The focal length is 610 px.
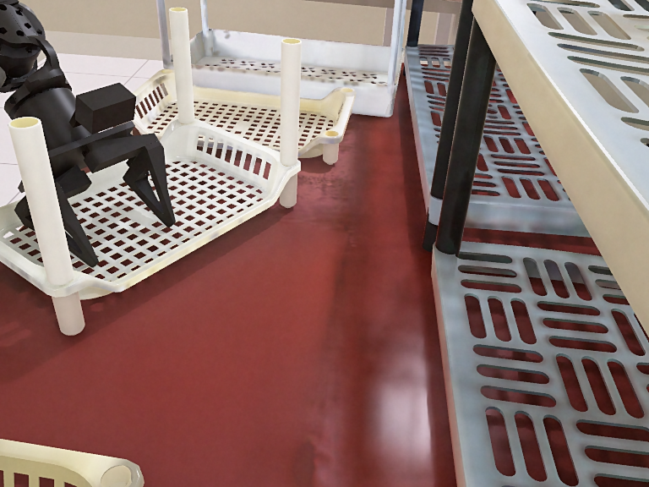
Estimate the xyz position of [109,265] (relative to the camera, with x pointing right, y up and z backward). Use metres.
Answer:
(-0.195, -0.020, -0.555)

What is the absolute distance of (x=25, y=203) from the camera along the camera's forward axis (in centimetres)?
52.8

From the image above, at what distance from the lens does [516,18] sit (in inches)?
13.57

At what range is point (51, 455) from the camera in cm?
34.2

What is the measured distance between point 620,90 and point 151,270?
1.302 feet

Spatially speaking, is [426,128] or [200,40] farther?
[200,40]

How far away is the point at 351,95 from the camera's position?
875 millimetres

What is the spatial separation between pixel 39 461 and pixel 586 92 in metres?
0.335

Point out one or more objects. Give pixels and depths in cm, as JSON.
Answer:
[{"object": "white basket", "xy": [179, 138], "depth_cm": 73.1}, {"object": "grey shoe rack", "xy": [556, 117], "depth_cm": 24.1}, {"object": "white tube", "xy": [24, 146], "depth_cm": 40.1}, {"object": "cream basket", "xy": [249, 102], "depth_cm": 92.9}]

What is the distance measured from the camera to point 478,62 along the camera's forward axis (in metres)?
0.459

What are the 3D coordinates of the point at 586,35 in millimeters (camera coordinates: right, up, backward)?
(144, 114, -335)

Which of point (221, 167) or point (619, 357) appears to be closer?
point (619, 357)

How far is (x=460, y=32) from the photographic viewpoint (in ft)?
1.679

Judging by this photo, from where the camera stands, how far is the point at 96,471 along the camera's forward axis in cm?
33.6

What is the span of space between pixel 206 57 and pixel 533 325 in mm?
834

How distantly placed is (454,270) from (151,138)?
31.3 centimetres

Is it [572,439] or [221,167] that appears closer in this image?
[572,439]

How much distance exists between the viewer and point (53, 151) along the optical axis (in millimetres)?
528
